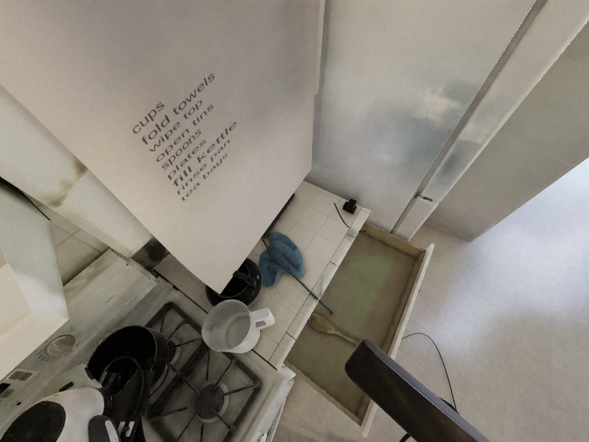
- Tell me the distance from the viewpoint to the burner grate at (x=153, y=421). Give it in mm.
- About 636 mm.
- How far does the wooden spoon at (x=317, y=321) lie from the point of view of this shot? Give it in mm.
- About 929 mm.
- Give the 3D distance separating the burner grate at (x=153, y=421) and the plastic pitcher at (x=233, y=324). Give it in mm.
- About 321 mm.
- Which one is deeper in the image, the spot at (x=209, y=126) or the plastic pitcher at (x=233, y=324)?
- The plastic pitcher at (x=233, y=324).
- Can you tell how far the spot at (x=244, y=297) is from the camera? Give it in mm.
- About 743 mm.
